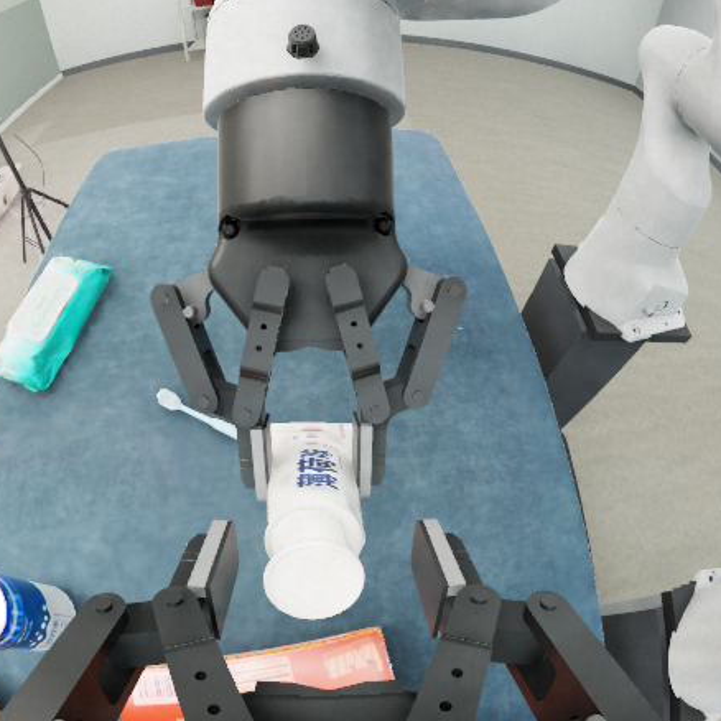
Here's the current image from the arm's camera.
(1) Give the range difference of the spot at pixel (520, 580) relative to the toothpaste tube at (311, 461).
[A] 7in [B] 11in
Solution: [A]
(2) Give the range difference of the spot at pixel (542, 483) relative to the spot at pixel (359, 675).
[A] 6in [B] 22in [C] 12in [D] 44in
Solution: [A]
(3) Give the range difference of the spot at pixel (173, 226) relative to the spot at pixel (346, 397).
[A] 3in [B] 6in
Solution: [B]
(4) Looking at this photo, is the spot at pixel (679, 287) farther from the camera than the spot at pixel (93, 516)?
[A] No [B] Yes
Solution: [B]
